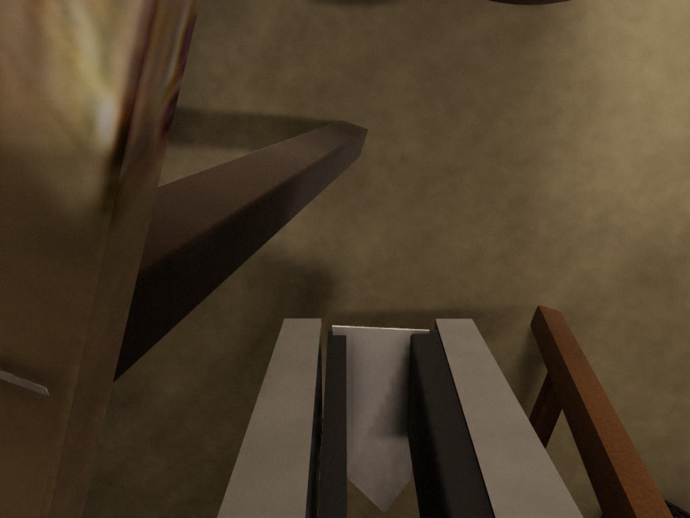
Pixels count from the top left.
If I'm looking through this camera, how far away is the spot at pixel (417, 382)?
Relative to the camera, the spot at pixel (417, 382) sits at a depth of 2.5 inches.
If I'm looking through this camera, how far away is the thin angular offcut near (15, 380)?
Relative to the camera, the thin angular offcut near (15, 380) sits at a depth of 3.9 inches.
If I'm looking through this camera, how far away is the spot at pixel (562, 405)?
Relative to the camera, the spot at pixel (562, 405) sits at a depth of 26.6 inches.
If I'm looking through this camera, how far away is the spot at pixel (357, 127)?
Relative to the camera, the spot at pixel (357, 127) sits at a depth of 33.4 inches.
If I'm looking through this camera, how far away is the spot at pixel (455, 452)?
Relative to the camera, the spot at pixel (455, 452) sits at a depth of 2.0 inches.
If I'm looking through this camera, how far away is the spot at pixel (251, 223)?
Relative to the camera, the spot at pixel (251, 223) sits at a depth of 13.3 inches.
